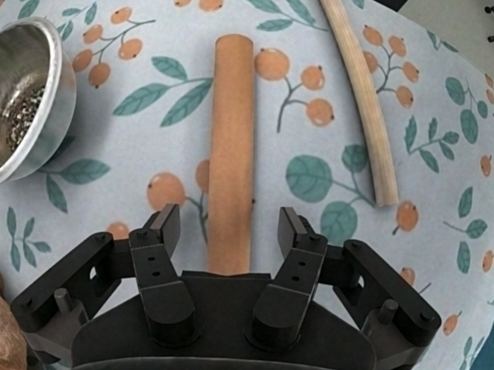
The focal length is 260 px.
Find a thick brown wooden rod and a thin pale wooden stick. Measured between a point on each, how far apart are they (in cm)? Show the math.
Thick brown wooden rod: at (229, 249), depth ≈ 15.3 cm
Thin pale wooden stick: at (367, 97), depth ≈ 16.0 cm
Offset across the image ≈ 14.3 cm
Depth offset = 16.0 - 15.3 = 0.7 cm
Distance = √(offset across the image² + depth offset²) = √(14.3² + 0.7²) = 14.3 cm
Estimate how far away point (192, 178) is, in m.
0.18
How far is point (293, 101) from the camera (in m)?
0.18
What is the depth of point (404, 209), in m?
0.18
